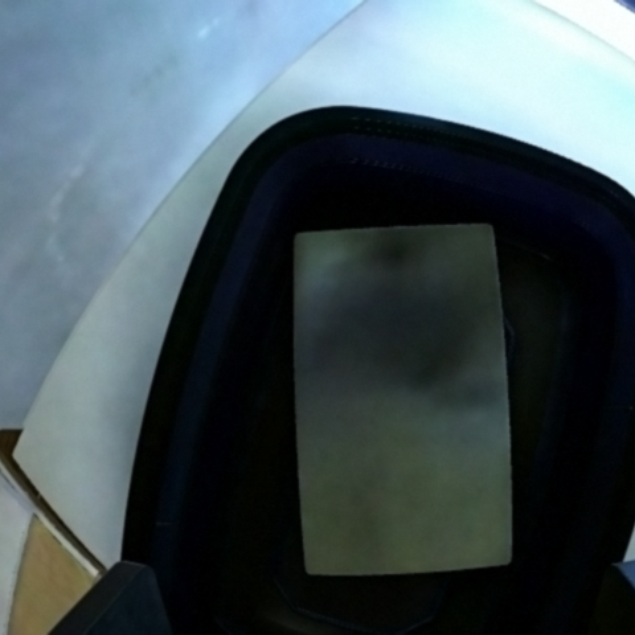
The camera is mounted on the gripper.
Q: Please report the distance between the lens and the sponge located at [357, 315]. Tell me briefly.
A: 13.5 cm.
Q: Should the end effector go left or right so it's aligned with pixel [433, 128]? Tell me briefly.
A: From what I can see, right.
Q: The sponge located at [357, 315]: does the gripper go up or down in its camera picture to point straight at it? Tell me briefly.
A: Move the hand up.
